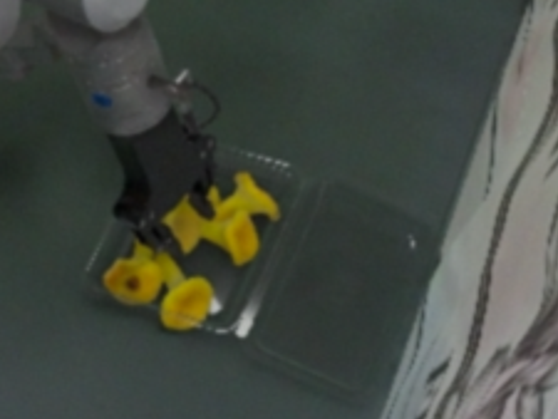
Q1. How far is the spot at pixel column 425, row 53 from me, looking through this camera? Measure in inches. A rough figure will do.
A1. 41 inches.

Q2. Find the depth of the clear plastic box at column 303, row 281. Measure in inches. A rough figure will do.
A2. 36 inches.

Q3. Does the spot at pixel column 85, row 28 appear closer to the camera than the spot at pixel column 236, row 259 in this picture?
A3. Yes.

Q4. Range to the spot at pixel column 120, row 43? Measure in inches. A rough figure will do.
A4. 28 inches.

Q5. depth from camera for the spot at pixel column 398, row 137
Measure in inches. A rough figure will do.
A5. 40 inches.

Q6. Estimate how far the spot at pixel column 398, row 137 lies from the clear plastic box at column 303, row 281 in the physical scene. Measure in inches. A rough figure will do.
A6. 7 inches.

